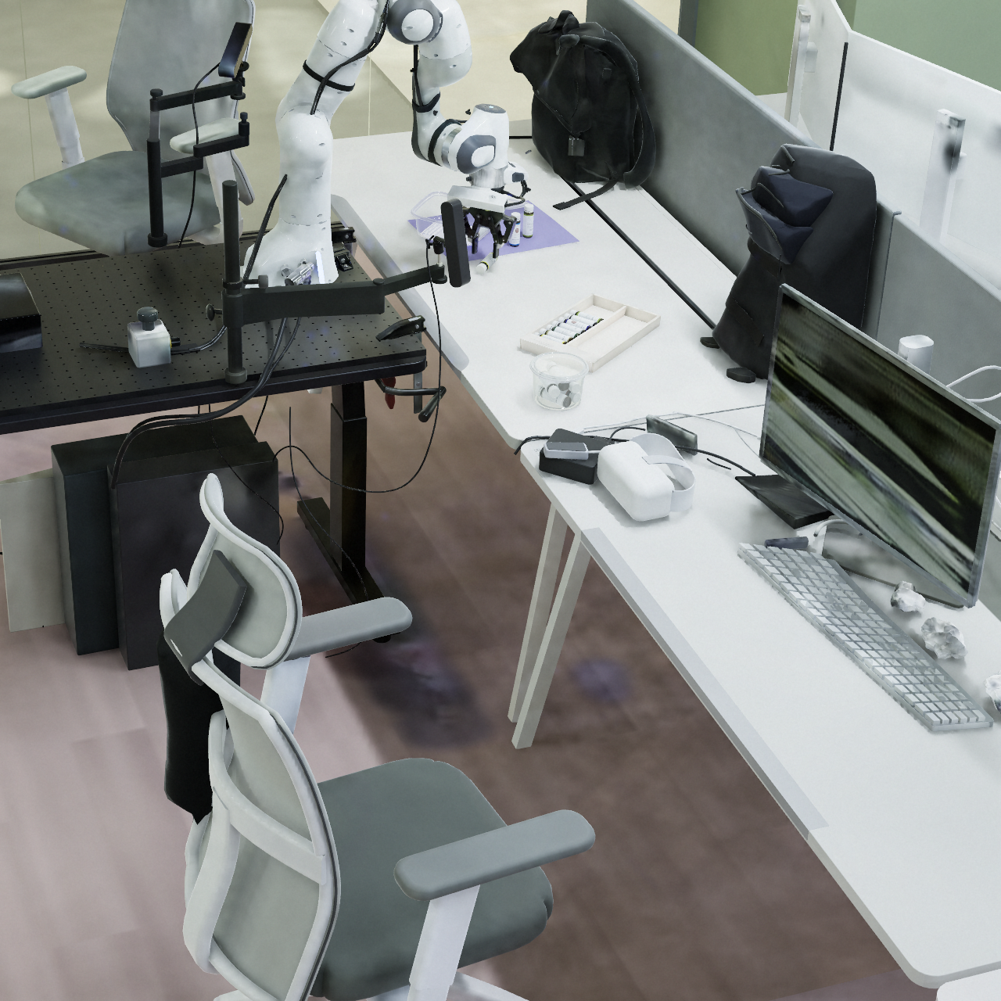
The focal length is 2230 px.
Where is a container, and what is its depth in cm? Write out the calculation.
Pixel: (565, 392)
Edge pixels: (533, 390), (581, 394)
Size in pixels = √((581 - 533)² + (394 - 390)²) = 48 px
Actual size ≈ 9.8 cm
Distance = focal length × actual size / size in pixels = 2230 × 9.8 / 48 = 455.3 cm
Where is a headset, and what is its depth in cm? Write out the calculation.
Pixel: (627, 486)
Edge pixels: (608, 491), (687, 463)
Size in pixels = √((687 - 608)² + (491 - 463)²) = 84 px
Actual size ≈ 16.2 cm
Distance = focal length × actual size / size in pixels = 2230 × 16.2 / 84 = 430.1 cm
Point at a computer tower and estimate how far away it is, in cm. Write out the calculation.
Pixel: (77, 461)
Edge pixels: (89, 438), (105, 650)
Size in pixels = √((105 - 89)² + (650 - 438)²) = 213 px
Actual size ≈ 48.7 cm
Distance = focal length × actual size / size in pixels = 2230 × 48.7 / 213 = 509.9 cm
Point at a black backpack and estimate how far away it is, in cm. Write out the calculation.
Pixel: (589, 133)
Edge pixels: (548, 19), (601, 194)
Size in pixels = √((601 - 548)² + (194 - 19)²) = 183 px
Actual size ≈ 48.0 cm
Distance = focal length × actual size / size in pixels = 2230 × 48.0 / 183 = 584.9 cm
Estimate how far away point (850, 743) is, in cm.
360.4
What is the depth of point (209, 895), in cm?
357.2
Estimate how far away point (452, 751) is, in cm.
472.2
